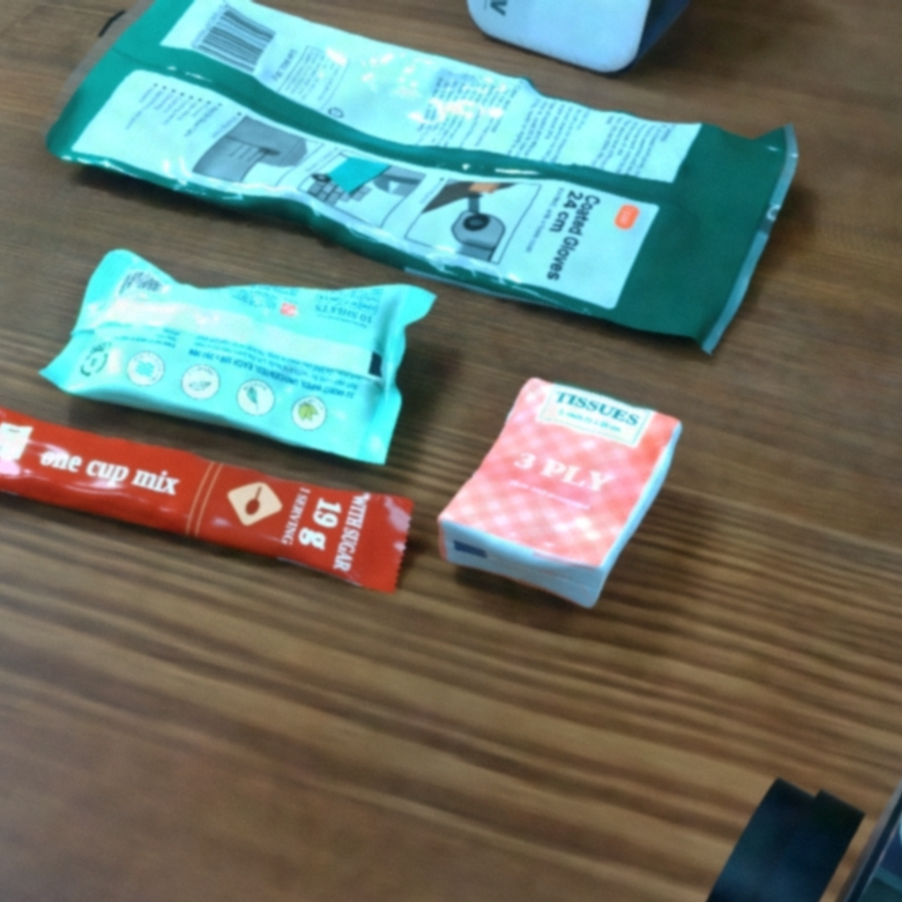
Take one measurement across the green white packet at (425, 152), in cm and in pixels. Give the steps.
Actual span ≈ 29.9 cm
Opposite edges: (81, 61), (765, 242)
Span in the image = √((765 - 81)² + (242 - 61)²) = 708 px
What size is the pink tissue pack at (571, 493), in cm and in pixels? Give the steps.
Actual span ≈ 5.2 cm
Opposite edges: (482, 464), (642, 517)
Span in the image = √((642 - 482)² + (517 - 464)²) = 169 px
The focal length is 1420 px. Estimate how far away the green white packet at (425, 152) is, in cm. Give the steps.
Depth = focal length × actual span / span in the image = 1420 × 29.9 / 708 = 60.0 cm
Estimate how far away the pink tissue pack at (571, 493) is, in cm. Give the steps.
Depth = focal length × actual span / span in the image = 1420 × 5.2 / 169 = 43.7 cm
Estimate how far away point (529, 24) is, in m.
0.660
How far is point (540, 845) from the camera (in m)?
0.383
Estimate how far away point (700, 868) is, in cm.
37.8
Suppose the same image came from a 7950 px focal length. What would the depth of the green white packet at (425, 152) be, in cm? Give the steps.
Depth = focal length × actual span / span in the image = 7950 × 29.9 / 708 = 335.7 cm
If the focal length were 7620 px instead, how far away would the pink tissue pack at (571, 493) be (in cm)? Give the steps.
Depth = focal length × actual span / span in the image = 7620 × 5.2 / 169 = 234.5 cm
